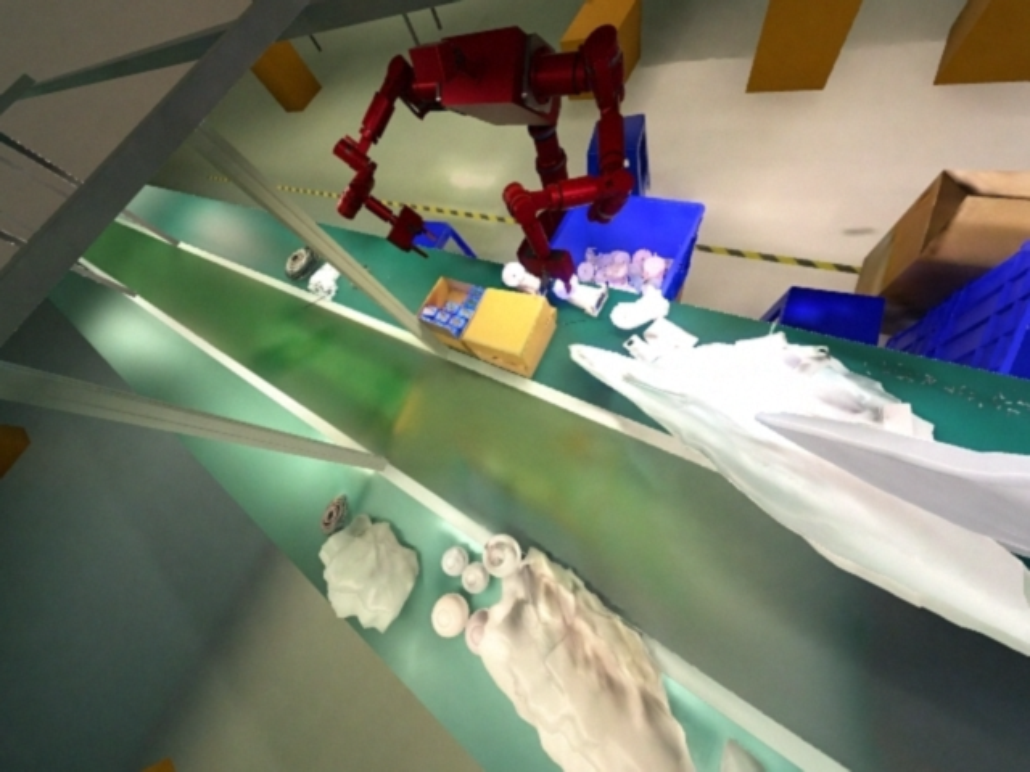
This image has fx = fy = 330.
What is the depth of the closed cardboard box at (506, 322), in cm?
106.5
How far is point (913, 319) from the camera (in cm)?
131.7
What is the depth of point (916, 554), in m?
0.527
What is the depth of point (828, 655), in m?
0.643
